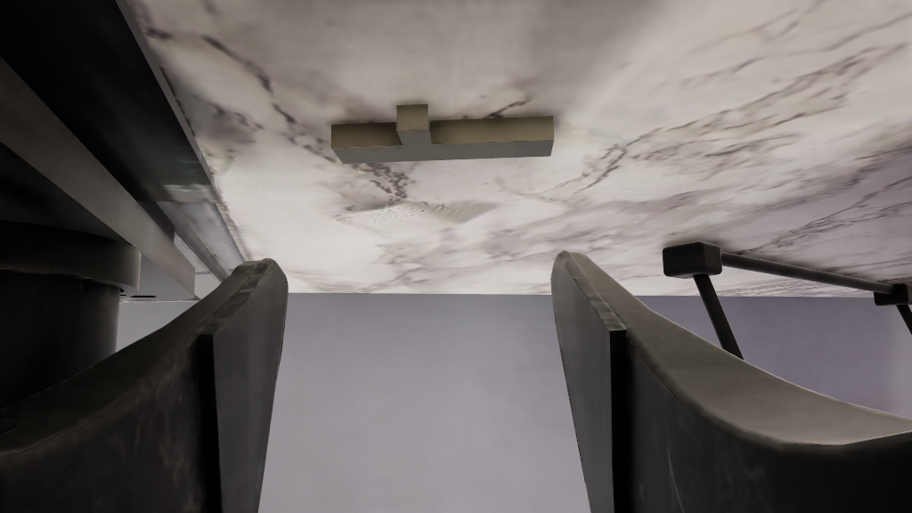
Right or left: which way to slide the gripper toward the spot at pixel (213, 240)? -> left
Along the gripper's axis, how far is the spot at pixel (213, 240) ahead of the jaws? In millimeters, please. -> 72 millimeters
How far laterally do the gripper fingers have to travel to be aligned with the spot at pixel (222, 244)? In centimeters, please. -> left by 8.0 centimeters
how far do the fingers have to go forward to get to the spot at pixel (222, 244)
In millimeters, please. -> 74 millimeters
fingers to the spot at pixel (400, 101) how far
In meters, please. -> 0.030 meters
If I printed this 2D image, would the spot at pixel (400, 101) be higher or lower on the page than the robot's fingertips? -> higher
